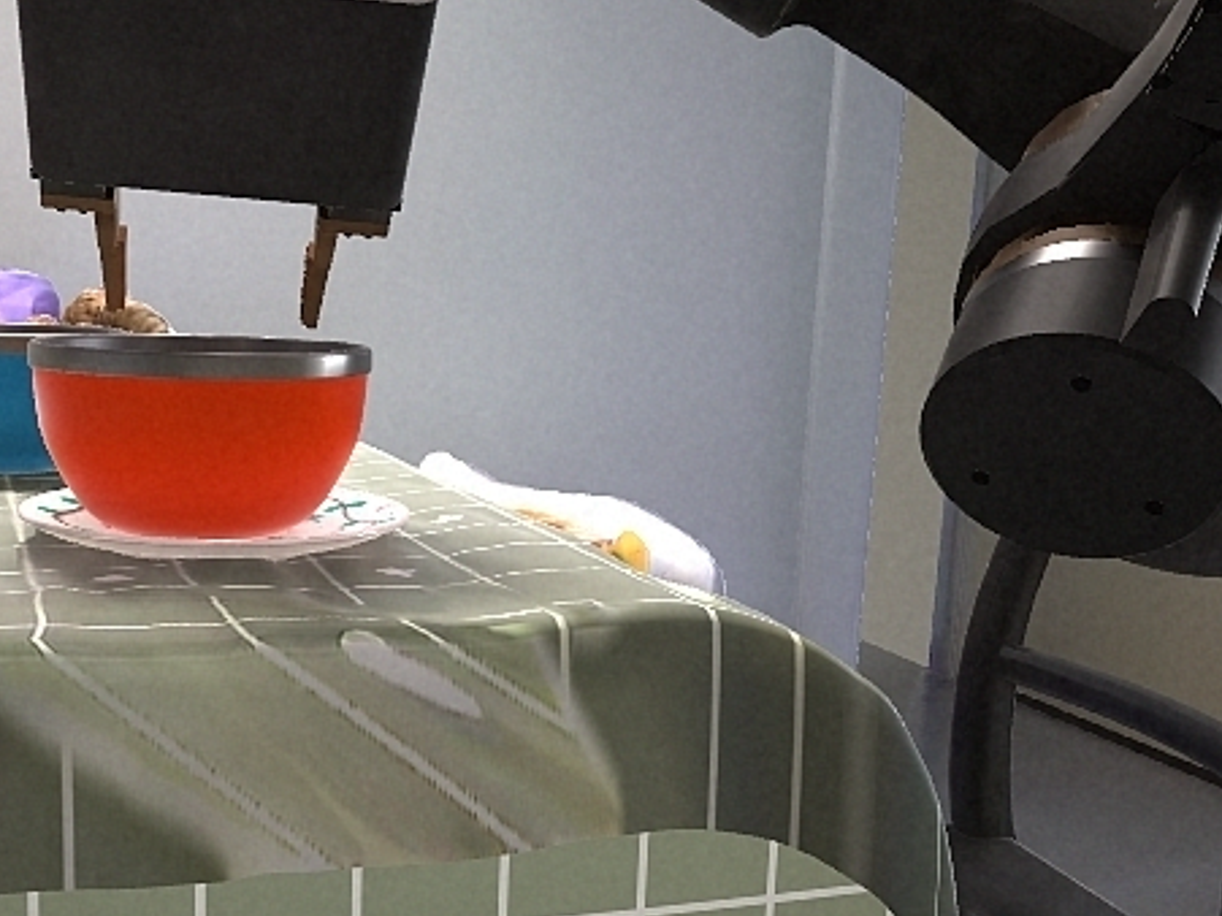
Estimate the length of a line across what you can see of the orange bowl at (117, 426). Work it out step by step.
True size ≈ 10.8 cm
Edge pixels: (43, 436), (356, 436)
Size in the image = 356 - 43 = 313 px
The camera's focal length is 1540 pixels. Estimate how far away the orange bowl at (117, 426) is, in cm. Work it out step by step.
Depth = focal length × true size / size in the image = 1540 × 10.8 / 313 = 53.1 cm
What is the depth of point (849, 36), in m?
0.408
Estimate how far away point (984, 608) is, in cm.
111.3
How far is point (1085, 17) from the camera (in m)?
0.383
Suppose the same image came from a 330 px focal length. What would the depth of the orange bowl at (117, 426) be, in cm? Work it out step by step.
Depth = focal length × true size / size in the image = 330 × 10.8 / 313 = 11.4 cm
